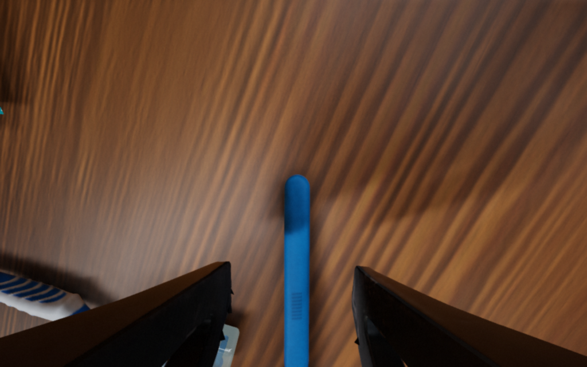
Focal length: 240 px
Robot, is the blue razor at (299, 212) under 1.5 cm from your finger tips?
no

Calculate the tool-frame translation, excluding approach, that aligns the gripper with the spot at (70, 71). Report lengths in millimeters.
83 left and 68 up

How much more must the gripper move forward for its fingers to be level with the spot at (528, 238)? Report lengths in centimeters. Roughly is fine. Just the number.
3

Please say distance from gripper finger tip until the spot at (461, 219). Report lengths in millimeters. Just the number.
81

